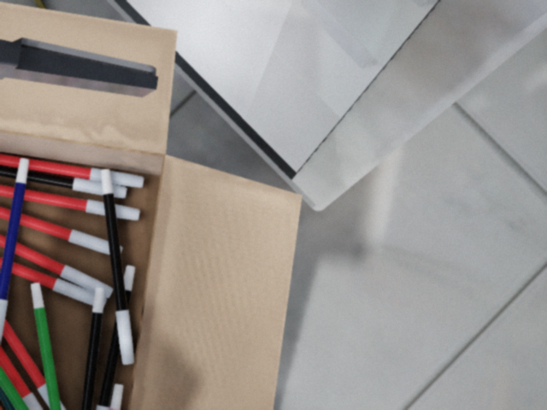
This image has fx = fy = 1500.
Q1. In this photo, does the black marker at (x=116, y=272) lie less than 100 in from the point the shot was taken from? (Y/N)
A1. Y

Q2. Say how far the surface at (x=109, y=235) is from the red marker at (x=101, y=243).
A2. The distance from the surface at (x=109, y=235) to the red marker at (x=101, y=243) is 0.4 in.

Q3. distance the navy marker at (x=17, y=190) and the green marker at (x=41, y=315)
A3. The Euclidean distance from the navy marker at (x=17, y=190) to the green marker at (x=41, y=315) measures 3.7 in.

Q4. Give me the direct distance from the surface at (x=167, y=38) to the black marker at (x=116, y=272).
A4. The actual distance between the surface at (x=167, y=38) and the black marker at (x=116, y=272) is close to 7.2 in.

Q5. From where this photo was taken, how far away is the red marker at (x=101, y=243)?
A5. The estimated depth of the red marker at (x=101, y=243) from the camera is 44.2 in.

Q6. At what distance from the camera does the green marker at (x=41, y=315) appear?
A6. From the look of it, the green marker at (x=41, y=315) is 43.4 in from the camera.

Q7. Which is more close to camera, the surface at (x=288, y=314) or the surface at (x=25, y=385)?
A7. Looking at the surface at (x=288, y=314) and the surface at (x=25, y=385), the camera sits closer to the surface at (x=25, y=385).

